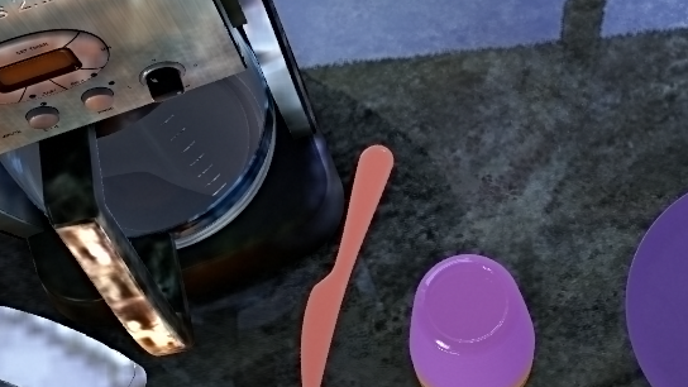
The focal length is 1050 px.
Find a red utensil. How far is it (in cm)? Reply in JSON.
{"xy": [315, 314], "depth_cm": 67.7}
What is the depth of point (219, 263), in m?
0.665
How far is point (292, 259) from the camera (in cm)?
69.1
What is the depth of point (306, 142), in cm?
68.1
